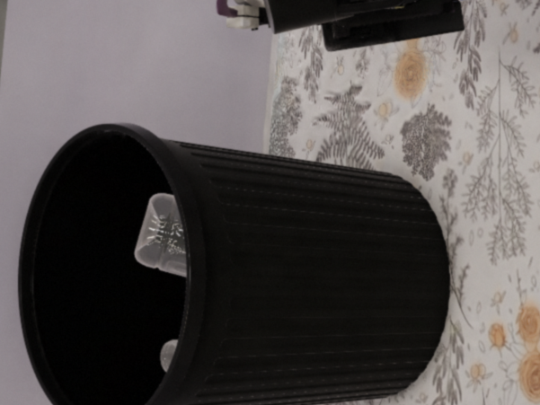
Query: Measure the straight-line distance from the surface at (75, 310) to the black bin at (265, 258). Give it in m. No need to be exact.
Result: 0.2 m.
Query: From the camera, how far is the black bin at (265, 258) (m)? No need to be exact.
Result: 2.3 m.
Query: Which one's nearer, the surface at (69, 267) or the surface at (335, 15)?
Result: The surface at (335, 15).
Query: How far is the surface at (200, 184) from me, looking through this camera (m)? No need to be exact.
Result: 2.3 m.
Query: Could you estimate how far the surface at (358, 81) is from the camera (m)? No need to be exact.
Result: 2.6 m.
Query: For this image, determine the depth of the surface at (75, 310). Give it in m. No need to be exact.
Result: 2.5 m.
